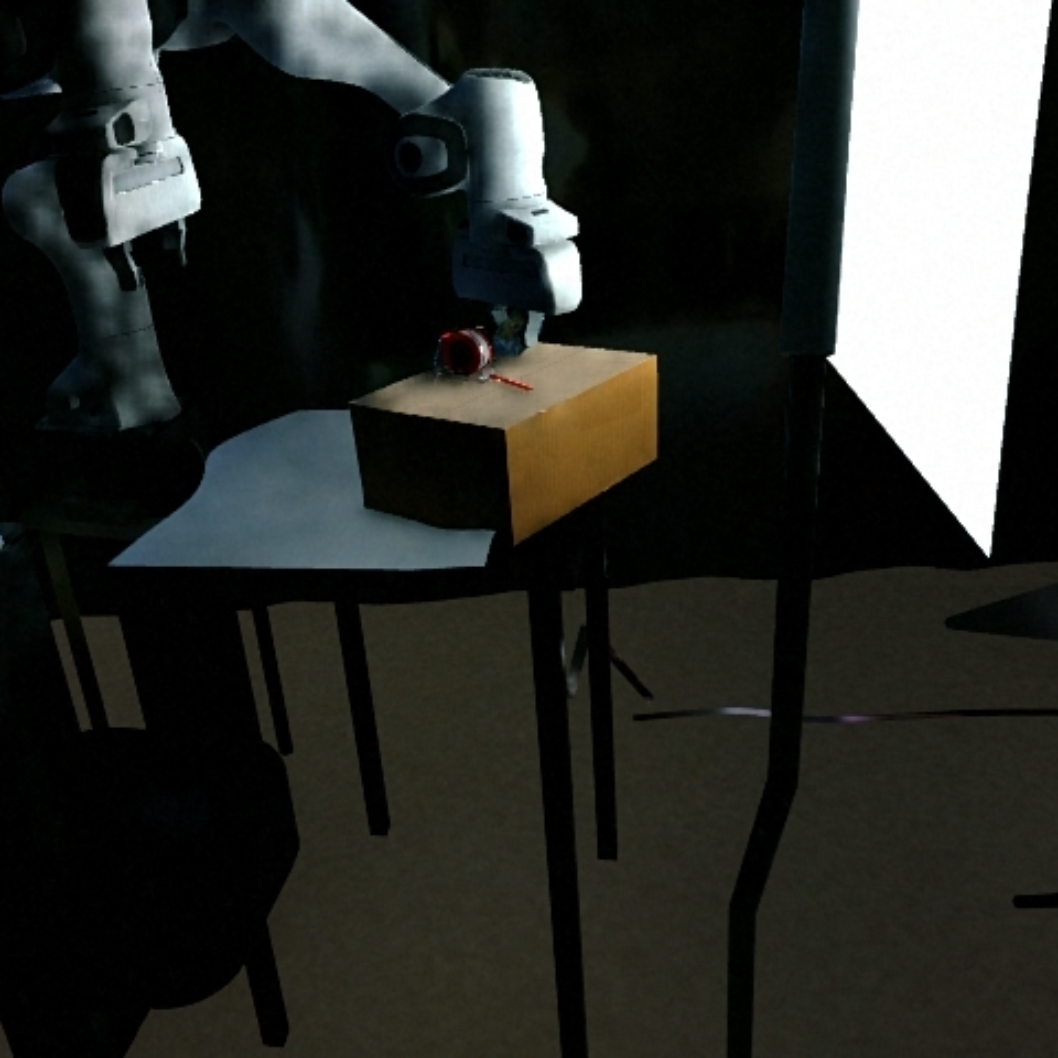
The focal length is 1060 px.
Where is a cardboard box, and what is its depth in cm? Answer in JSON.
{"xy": [459, 446], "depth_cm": 106.5}
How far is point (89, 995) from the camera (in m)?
1.375
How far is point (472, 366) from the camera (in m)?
1.177
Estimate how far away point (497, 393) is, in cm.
113.0
